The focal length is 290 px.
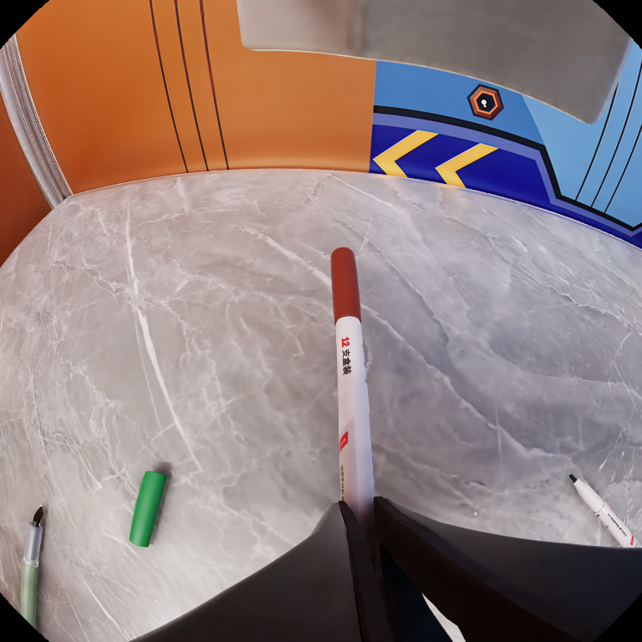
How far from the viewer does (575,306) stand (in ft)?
0.607

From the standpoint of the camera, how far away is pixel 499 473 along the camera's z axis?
118 mm

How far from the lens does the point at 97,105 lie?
27.0 centimetres

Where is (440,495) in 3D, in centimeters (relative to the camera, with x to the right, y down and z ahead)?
(5.8, 8.5, 11.5)

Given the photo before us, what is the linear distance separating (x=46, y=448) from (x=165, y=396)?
4.34 inches

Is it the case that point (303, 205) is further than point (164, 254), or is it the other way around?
point (303, 205)

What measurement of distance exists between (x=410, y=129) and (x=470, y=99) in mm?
88

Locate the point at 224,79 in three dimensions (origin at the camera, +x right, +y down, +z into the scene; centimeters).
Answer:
(-12.1, -30.3, 26.1)

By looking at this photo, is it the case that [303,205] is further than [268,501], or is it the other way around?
[303,205]

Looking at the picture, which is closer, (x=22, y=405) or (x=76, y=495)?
(x=76, y=495)

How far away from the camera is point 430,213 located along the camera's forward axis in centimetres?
26.1

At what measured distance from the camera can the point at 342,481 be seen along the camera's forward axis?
0.246 feet

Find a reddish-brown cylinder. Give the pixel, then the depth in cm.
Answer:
(343, 263), 12.7 cm

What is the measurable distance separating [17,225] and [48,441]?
51.2 cm

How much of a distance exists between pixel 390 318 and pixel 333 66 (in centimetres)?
29.7

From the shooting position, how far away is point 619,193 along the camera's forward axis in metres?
0.245

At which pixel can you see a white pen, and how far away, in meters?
[359, 453], 0.078 meters

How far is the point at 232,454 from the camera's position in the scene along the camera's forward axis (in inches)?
5.16

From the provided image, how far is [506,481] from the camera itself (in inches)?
4.52
